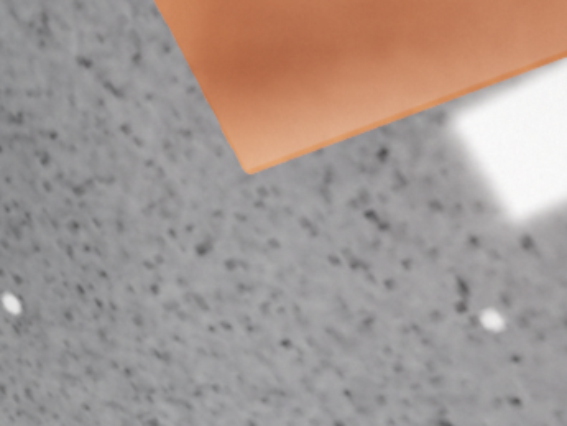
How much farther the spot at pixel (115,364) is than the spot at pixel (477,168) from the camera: 66 mm.
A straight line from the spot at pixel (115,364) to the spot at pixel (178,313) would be 26 mm long.
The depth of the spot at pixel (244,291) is 245 mm.
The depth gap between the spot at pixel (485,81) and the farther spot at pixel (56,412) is 159 mm.
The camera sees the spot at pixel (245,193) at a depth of 234 mm.
